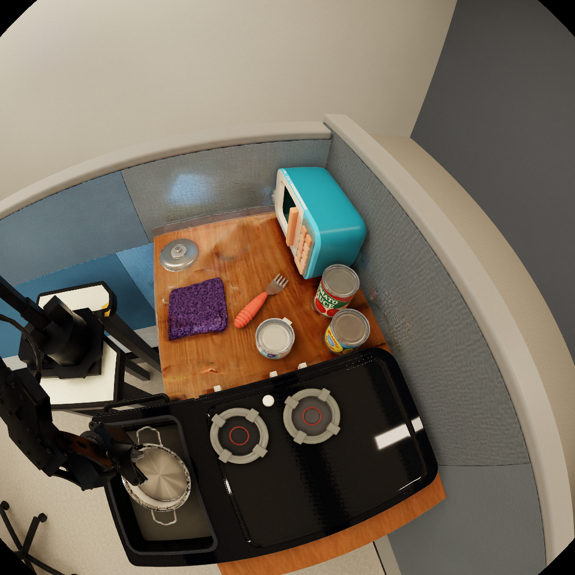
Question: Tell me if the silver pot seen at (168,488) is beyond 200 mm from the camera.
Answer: Yes

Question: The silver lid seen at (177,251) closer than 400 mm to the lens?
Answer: No

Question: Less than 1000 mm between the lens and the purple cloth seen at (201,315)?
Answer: Yes

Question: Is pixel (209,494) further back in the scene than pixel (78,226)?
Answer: No

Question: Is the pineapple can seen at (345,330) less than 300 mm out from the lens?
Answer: No

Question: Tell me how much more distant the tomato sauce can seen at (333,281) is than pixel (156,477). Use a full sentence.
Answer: The difference in camera distance, the tomato sauce can seen at (333,281) minus pixel (156,477), is 167 mm.

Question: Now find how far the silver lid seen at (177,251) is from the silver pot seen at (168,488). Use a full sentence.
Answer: The silver pot seen at (168,488) and the silver lid seen at (177,251) sit about 454 mm from each other.

